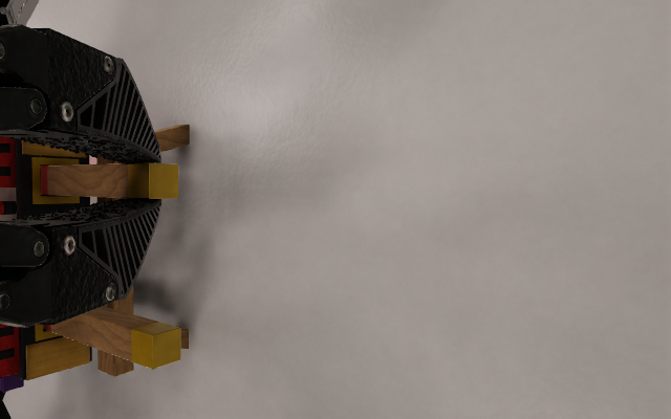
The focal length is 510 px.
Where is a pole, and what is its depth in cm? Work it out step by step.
Pixel: (137, 183)
Endpoints: (109, 163), (109, 197)
Span in the image = 197 − 163 = 34 px
Actual span ≈ 1.3 cm
Distance = focal length × actual span ÷ span in the image = 510 × 1.3 ÷ 34 = 19.5 cm
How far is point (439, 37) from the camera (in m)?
0.21
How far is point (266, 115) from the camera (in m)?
0.27
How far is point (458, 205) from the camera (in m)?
0.21
